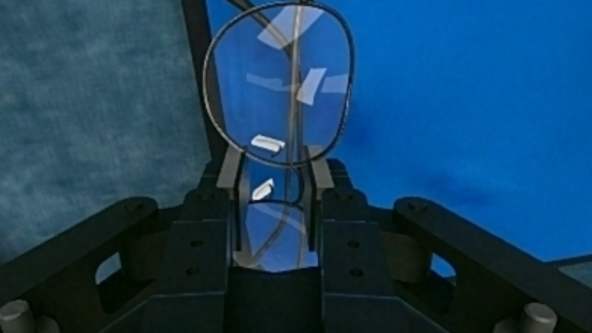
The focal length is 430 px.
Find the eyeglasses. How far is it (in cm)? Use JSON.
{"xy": [267, 65], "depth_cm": 13.0}
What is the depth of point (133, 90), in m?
0.174
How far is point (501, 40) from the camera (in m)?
0.181
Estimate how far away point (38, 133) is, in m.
0.179
